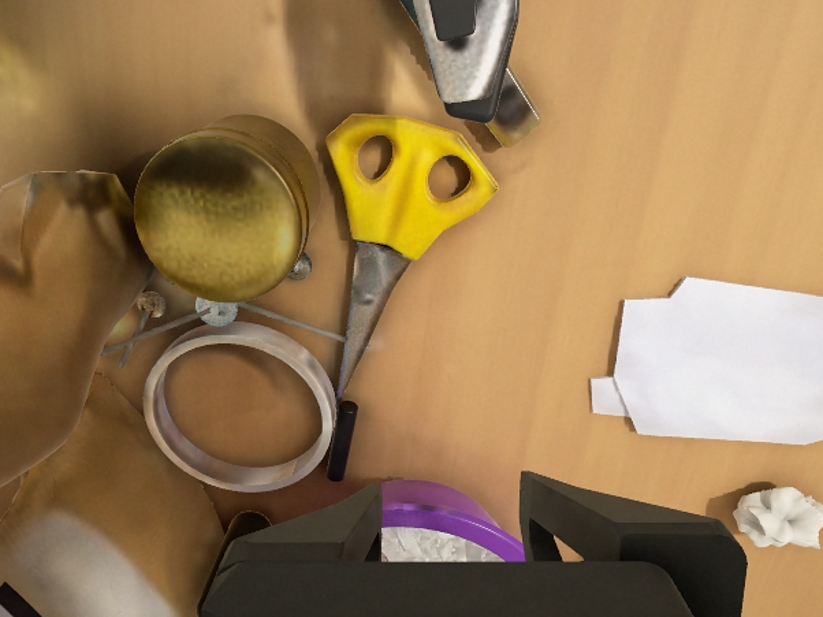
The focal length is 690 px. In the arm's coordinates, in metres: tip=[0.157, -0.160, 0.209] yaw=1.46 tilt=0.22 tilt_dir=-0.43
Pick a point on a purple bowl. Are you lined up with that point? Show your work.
Purple bowl: pixel (457, 521)
Going straight down, the gripper lands at: (455, 275)
Gap right in the image ≈ 0.004 m
Gap up in the image ≈ -0.094 m
Image right, in the arm's axes = (cos(yaw), sin(yaw)) = (cos(1.46), sin(1.46)) = (0.111, 0.994)
Image up, in the arm's axes = (-sin(yaw), cos(yaw)) = (-0.994, 0.111)
Move = gap right × image right + gap up × image up = 0.004 × (0.111, 0.994) + (-0.094) × (-0.994, 0.111) = (0.094, -0.006) m
Target = tip + move = (0.157, -0.160) + (0.094, -0.006) = (0.251, -0.166) m
Length of the move = √(0.094² + (-0.006)²) = 0.094 m
Lined up (within 0.02 m)? 0.094 ≥ 0.02, so no
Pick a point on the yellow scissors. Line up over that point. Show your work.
Yellow scissors: pixel (409, 207)
Going straight down, the gripper lands at: (455, 275)
Gap right in the image ≈ -0.020 m
Gap up in the image ≈ 0.035 m
Image right, in the arm's axes = (cos(yaw), sin(yaw)) = (cos(1.46), sin(1.46)) = (0.111, 0.994)
Image up, in the arm's axes = (-sin(yaw), cos(yaw)) = (-0.994, 0.111)
Move = gap right × image right + gap up × image up = -0.020 × (0.111, 0.994) + 0.035 × (-0.994, 0.111) = (-0.037, -0.016) m
Target = tip + move = (0.157, -0.160) + (-0.037, -0.016) = (0.120, -0.176) m
Length of the move = √((-0.037)² + (-0.016)²) = 0.040 m
Lined up before moving (within 0.02 m)? 0.040 ≥ 0.02, so no
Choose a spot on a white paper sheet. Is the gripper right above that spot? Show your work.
White paper sheet: pixel (692, 389)
Going straight down, the gripper lands at: (455, 275)
Gap right in the image ≈ 0.116 m
Gap up in the image ≈ -0.056 m
Image right, in the arm's axes = (cos(yaw), sin(yaw)) = (cos(1.46), sin(1.46)) = (0.111, 0.994)
Image up, in the arm's axes = (-sin(yaw), cos(yaw)) = (-0.994, 0.111)
Move = gap right × image right + gap up × image up = 0.116 × (0.111, 0.994) + (-0.056) × (-0.994, 0.111) = (0.069, 0.109) m
Target = tip + move = (0.157, -0.160) + (0.069, 0.109) = (0.226, -0.051) m
Length of the move = √(0.069² + 0.109²) = 0.129 m
Lined up (within 0.02 m)? 0.129 ≥ 0.02, so no
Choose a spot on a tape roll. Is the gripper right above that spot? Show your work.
Tape roll: pixel (295, 352)
Going straight down, the gripper lands at: (455, 275)
Gap right in the image ≈ -0.075 m
Gap up in the image ≈ -0.039 m
Image right, in the arm's axes = (cos(yaw), sin(yaw)) = (cos(1.46), sin(1.46)) = (0.111, 0.994)
Image up, in the arm's axes = (-sin(yaw), cos(yaw)) = (-0.994, 0.111)
Move = gap right × image right + gap up × image up = -0.075 × (0.111, 0.994) + (-0.039) × (-0.994, 0.111) = (0.030, -0.079) m
Target = tip + move = (0.157, -0.160) + (0.030, -0.079) = (0.187, -0.239) m
Length of the move = √(0.030² + (-0.079)²) = 0.085 m
Lined up (within 0.02 m)? 0.085 ≥ 0.02, so no
